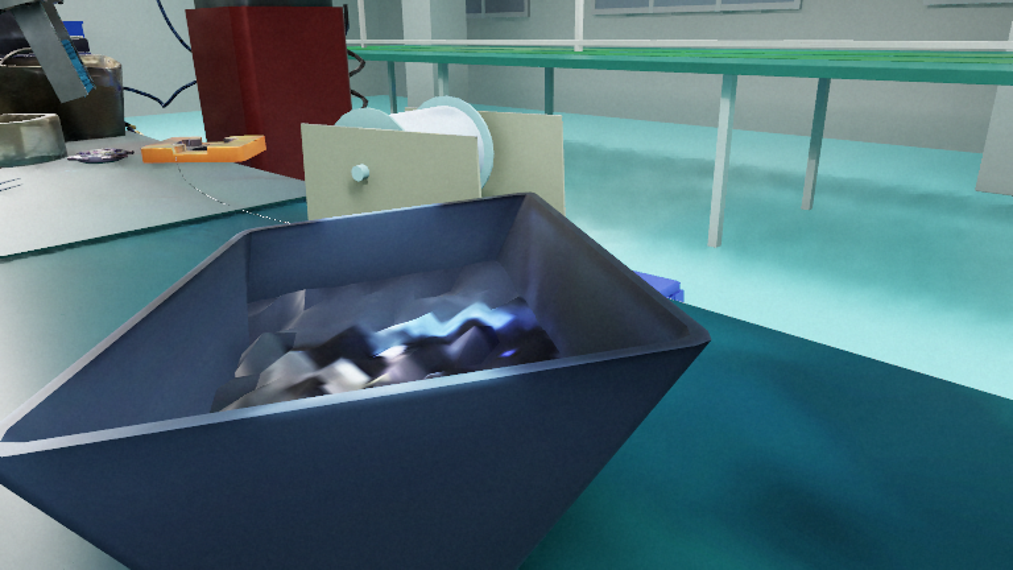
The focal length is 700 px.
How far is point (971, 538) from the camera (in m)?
0.170
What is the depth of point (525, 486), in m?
0.130
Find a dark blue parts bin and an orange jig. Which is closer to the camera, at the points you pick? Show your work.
Dark blue parts bin: pixel (412, 442), depth: about 11.5 cm
Orange jig: pixel (166, 147), depth: about 65.6 cm
Comparison: 11.5 < 65.6
Closer to the camera: dark blue parts bin
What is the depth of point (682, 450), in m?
0.207
